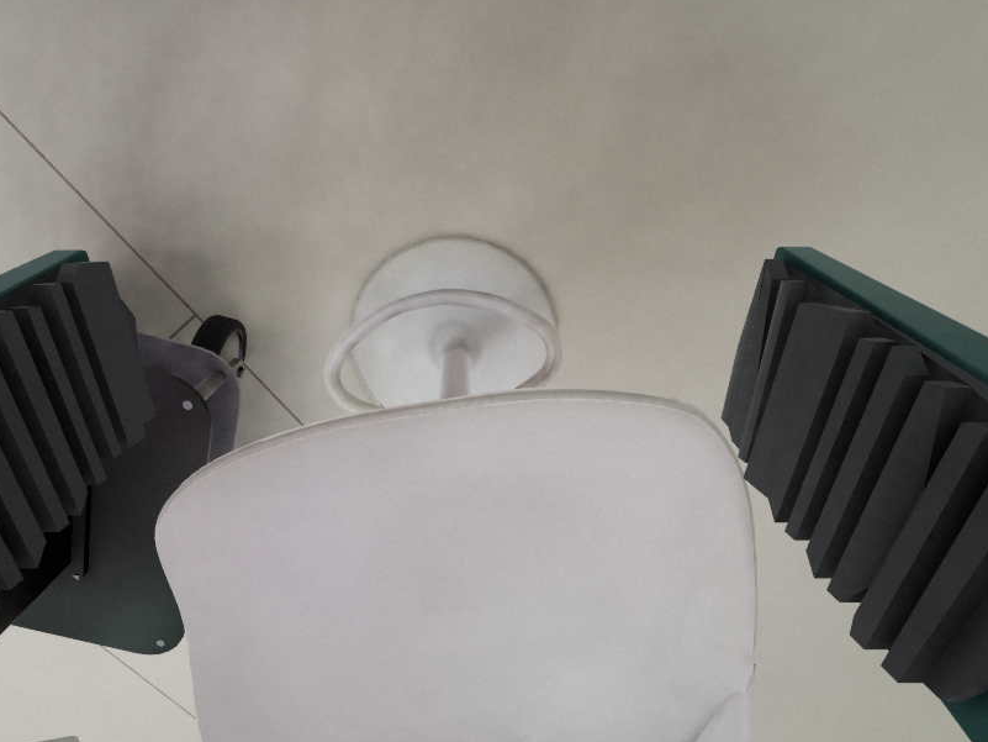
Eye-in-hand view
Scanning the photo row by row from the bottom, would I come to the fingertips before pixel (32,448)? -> No
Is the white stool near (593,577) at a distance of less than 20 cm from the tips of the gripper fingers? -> No
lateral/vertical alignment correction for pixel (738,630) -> 19.3 cm right / 29.8 cm down
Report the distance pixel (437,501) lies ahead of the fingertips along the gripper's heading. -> 22.7 cm
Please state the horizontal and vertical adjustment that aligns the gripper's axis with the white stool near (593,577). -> 10.0 cm right / 28.2 cm down
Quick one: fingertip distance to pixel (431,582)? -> 36.3 cm
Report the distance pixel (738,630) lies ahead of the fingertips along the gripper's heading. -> 19.1 cm
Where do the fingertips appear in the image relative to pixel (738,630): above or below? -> Above
